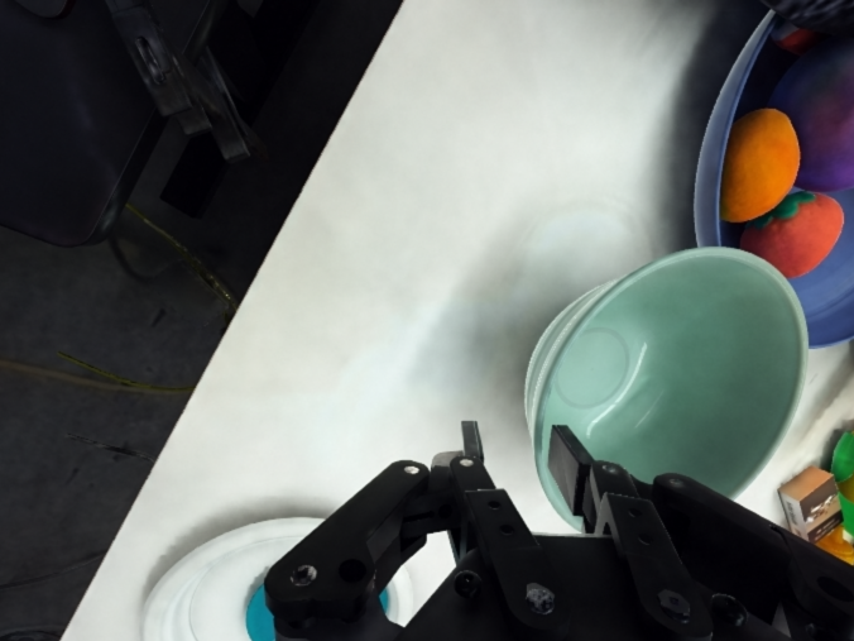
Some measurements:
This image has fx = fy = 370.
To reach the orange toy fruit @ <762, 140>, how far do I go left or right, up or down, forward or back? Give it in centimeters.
The hand-frame displacement from the fingertips to the orange toy fruit @ <762, 140> is 14.2 centimetres to the right, 14.4 centimetres up and 7.6 centimetres forward.
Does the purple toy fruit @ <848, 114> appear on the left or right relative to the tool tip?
To center on the purple toy fruit @ <848, 114>, the arm must translate right.
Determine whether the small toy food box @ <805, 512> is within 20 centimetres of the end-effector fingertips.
No.
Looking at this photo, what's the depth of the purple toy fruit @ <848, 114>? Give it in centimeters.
Relative to the camera, the purple toy fruit @ <848, 114> sits at a depth of 19.7 centimetres.
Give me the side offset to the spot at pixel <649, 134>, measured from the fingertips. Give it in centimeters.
Laterally, the spot at pixel <649, 134> lies away from the gripper tips by 9.8 centimetres to the right.
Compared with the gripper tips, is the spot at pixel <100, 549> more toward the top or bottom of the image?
The spot at pixel <100, 549> is closer to the bottom edge than the gripper tips.
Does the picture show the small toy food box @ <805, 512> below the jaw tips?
Yes.
